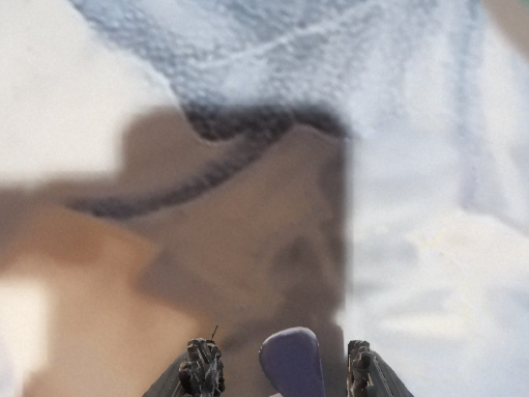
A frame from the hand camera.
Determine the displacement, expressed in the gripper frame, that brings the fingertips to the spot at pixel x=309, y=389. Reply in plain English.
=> Relative to the gripper's fingertips, the spot at pixel x=309, y=389 is positioned 0.6 centimetres to the right, 1.5 centimetres down and 1.0 centimetres forward.
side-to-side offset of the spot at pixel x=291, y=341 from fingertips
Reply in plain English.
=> Measured sideways from the fingers, the position of the spot at pixel x=291, y=341 is 0.2 centimetres to the right.
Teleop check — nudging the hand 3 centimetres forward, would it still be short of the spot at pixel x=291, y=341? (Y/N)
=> N.
